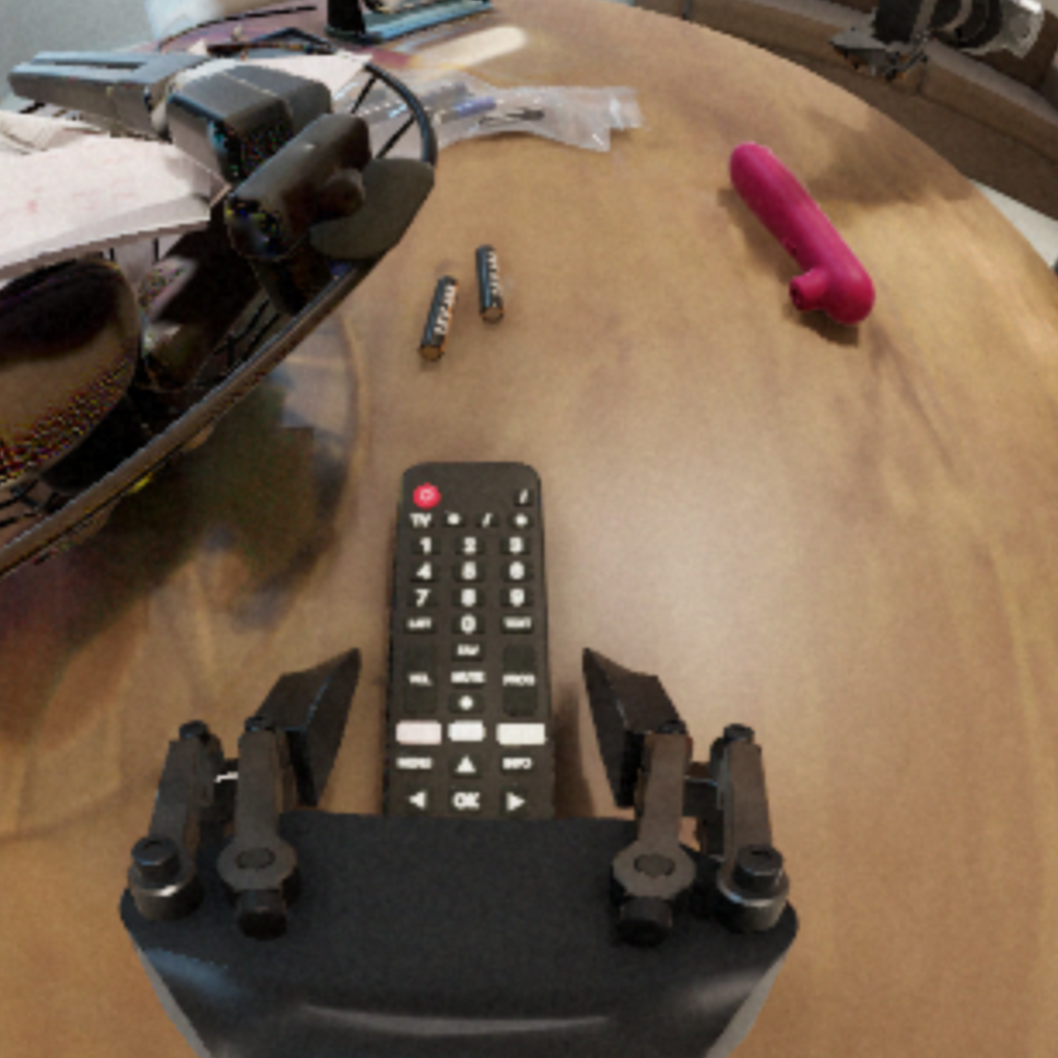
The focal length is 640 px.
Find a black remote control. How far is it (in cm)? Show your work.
Pixel: (449, 608)
Edge pixels: (389, 641), (547, 641)
Span in pixels = 547 - 389 = 158 px
Real span ≈ 4.5 cm
Depth = focal length × real span / span in pixels = 640 × 4.5 / 158 = 18.2 cm
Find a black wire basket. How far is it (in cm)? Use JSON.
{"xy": [132, 473], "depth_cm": 10.7}
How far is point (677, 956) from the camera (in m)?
0.065
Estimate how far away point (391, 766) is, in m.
0.163
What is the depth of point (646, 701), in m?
0.135
